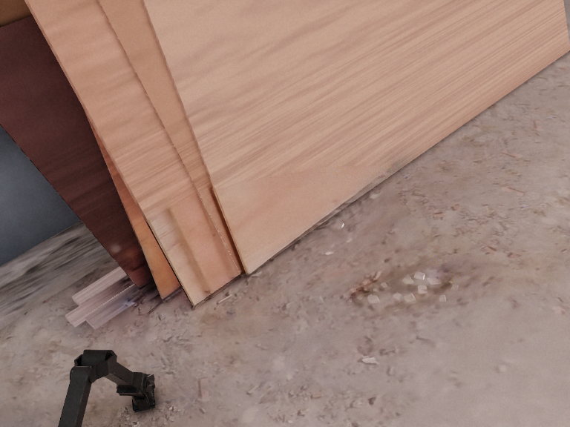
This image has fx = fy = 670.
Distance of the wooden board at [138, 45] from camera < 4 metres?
yes
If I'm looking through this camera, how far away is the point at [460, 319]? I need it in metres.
about 2.04 metres
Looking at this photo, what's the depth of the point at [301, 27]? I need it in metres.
about 2.27 metres
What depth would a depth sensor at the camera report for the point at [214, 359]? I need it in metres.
about 2.04 metres
